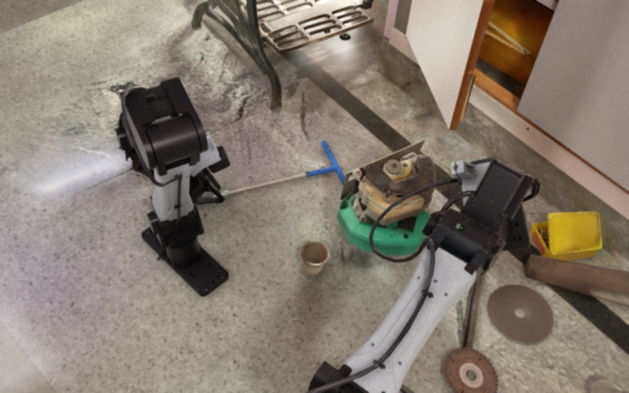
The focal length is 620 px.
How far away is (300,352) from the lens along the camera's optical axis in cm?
110.1

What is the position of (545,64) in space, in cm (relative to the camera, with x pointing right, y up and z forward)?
(44.7, 25.7, 119.9)

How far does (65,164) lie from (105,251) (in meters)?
0.27

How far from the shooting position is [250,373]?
1070 millimetres

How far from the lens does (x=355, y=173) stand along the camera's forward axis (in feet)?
3.69

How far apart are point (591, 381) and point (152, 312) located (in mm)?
798

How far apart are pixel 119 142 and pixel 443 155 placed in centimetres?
73.4

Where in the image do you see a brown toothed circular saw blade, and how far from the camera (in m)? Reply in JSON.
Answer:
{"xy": [459, 357], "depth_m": 1.092}

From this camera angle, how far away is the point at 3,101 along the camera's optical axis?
4.900 feet

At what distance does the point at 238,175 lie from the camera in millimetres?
1373

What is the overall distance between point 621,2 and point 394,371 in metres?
0.77

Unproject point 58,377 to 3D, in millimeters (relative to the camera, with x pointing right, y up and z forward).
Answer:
(-434, -308, 1047)

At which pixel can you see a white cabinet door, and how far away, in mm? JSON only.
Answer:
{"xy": [454, 40], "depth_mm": 1177}

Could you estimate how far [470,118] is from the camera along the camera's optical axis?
143.9 cm

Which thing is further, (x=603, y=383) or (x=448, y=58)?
(x=448, y=58)

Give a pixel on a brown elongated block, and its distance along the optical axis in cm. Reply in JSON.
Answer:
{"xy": [568, 276], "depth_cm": 118.9}

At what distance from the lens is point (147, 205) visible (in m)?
1.30

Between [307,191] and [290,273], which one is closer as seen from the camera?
[290,273]

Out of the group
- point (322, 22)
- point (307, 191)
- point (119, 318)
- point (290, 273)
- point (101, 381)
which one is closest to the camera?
point (101, 381)

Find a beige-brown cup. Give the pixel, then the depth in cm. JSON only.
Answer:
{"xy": [313, 261], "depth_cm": 122.8}

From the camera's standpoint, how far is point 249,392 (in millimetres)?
1048
